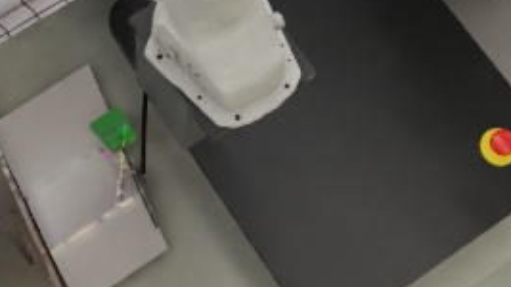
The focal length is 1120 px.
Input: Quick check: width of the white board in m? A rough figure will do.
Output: 0.2 meters
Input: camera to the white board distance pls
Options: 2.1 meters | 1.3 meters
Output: 2.1 meters
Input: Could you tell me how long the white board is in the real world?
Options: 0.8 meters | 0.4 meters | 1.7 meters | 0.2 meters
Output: 0.4 meters
